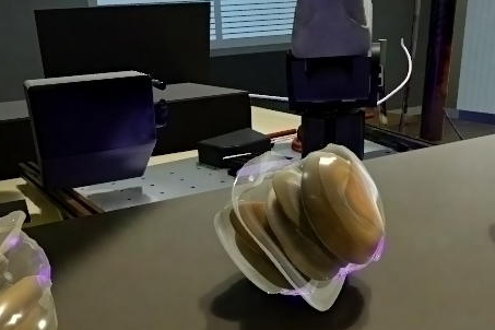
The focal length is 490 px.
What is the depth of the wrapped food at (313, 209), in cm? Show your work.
Physical size ≈ 3.7 cm
Edge pixels: (246, 276), (362, 162)
Apparent size = √((362 - 246)² + (276 - 162)²) = 163 px
Depth = focal length × physical size / apparent size = 490 × 3.7 / 163 = 11.1 cm
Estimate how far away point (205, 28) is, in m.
1.068
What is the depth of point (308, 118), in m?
0.477
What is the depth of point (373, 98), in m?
0.455
